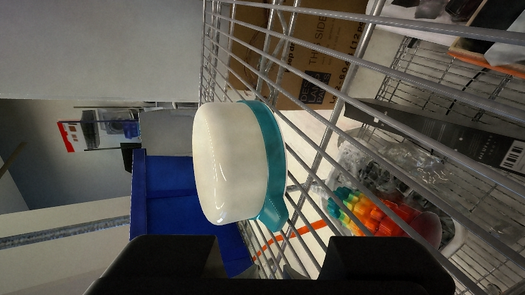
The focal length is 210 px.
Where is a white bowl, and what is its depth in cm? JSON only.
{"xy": [229, 160], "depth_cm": 16.3}
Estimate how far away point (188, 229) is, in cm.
28.4
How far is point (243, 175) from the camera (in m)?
0.168
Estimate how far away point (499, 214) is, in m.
0.579
